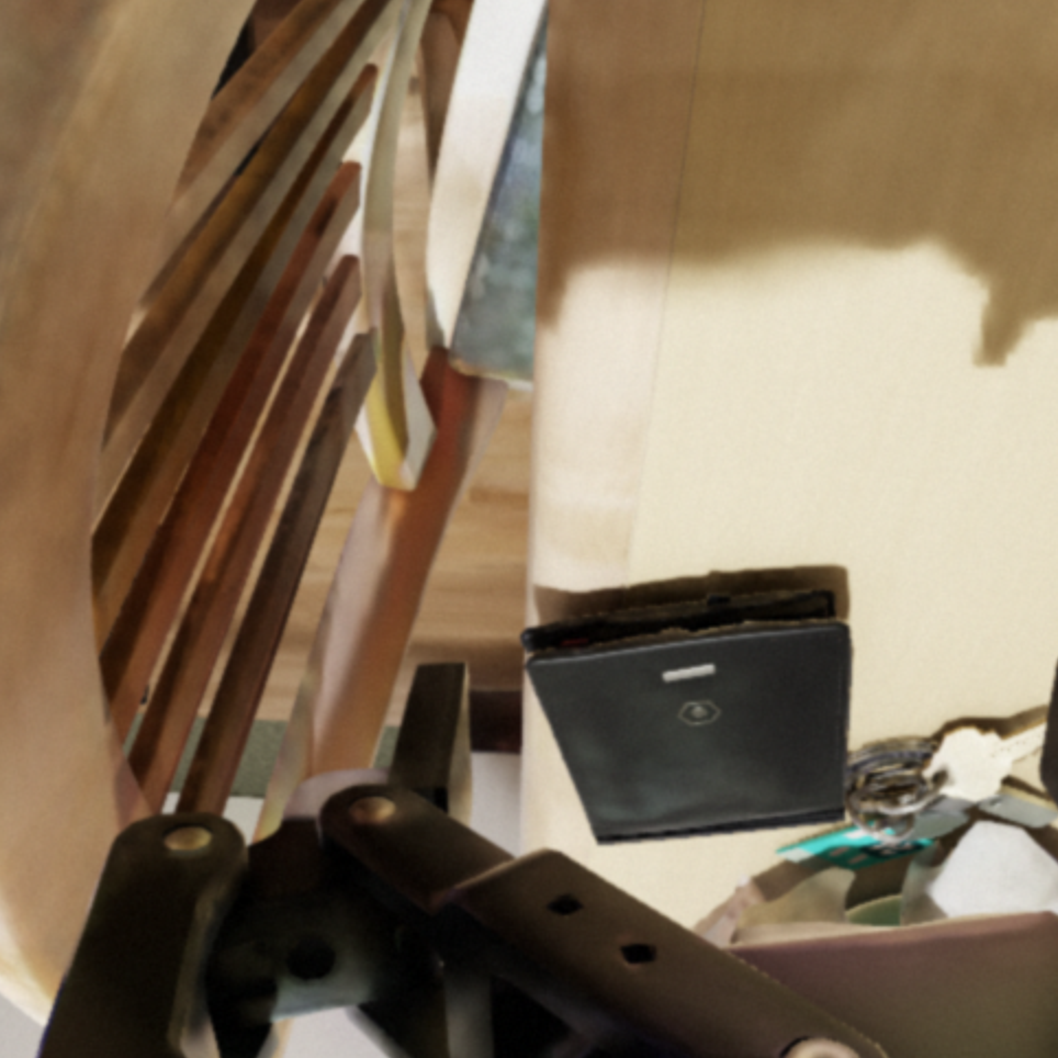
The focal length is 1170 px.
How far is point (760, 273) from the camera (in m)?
0.222
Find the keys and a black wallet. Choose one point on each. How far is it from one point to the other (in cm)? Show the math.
Keys: pixel (969, 778), depth ≈ 35.9 cm
Black wallet: pixel (648, 696), depth ≈ 29.9 cm
Difference across the image ≈ 11.2 cm
Depth difference = 35.9 - 29.9 = 6.0 cm
Straight-line distance = sqrt(difference across the image^2 + depth difference^2) = sqrt(11.2^2 + 6.0^2) = 12.7 cm
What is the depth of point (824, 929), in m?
0.102
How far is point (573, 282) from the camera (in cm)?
22.6
